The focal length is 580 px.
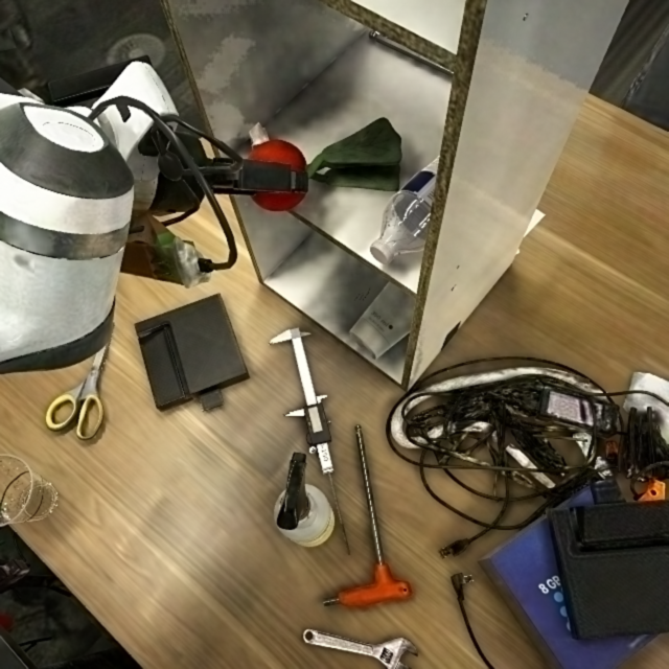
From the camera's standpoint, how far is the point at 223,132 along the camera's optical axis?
0.662 metres

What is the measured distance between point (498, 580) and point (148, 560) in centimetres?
47.4

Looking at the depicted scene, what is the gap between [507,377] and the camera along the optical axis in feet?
2.892

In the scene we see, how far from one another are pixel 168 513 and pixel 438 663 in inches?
16.45

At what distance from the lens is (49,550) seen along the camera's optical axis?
0.828m

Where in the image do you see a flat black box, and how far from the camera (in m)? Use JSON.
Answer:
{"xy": [213, 359], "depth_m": 0.904}

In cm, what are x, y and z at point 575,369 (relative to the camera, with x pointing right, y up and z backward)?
(37.1, -5.4, -89.4)

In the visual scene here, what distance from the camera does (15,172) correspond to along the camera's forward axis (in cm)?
35.7

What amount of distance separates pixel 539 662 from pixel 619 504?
22.9 cm

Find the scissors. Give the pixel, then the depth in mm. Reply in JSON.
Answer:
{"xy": [88, 387], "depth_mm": 911}

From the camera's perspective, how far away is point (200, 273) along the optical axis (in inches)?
19.31

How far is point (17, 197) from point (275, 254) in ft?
1.943

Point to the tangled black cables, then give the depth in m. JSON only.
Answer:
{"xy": [534, 446], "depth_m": 0.827}

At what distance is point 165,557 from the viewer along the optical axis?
81.6 cm

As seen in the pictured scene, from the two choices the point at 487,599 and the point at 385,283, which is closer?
the point at 487,599

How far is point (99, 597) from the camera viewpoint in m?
0.800

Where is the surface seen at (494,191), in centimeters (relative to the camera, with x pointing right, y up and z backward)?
(15.6, 13.8, -56.3)

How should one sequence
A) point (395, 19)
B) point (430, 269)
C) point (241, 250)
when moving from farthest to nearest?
point (241, 250), point (430, 269), point (395, 19)

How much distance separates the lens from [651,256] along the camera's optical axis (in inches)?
38.00

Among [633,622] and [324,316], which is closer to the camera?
[633,622]
